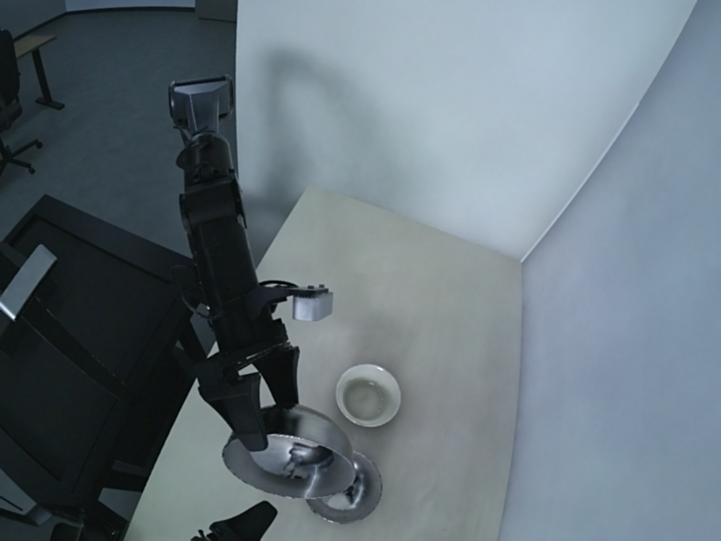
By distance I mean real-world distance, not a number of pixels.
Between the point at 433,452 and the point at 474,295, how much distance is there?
0.433m

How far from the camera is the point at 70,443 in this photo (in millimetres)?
495

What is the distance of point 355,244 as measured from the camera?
0.943 meters

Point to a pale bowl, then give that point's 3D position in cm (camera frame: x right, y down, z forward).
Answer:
(374, 392), at (2.8, 25.1, 70.9)

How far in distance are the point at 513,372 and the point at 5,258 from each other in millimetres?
961

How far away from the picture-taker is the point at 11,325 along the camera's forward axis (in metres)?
0.532

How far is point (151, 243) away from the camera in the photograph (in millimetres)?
795

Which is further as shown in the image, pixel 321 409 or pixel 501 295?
pixel 501 295

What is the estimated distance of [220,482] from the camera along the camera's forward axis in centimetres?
54.4

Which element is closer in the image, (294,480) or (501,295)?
(294,480)

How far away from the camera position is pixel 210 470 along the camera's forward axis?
1.816ft

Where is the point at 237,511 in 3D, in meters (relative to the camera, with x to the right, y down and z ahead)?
(-0.224, 0.438, 0.520)

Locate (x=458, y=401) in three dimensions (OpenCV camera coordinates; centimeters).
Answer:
(21.6, 29.1, 73.5)

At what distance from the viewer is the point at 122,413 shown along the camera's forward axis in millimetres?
553

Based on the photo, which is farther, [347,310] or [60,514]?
[347,310]

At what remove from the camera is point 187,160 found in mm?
342

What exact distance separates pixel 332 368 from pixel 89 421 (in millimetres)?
532

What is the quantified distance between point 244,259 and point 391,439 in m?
0.515
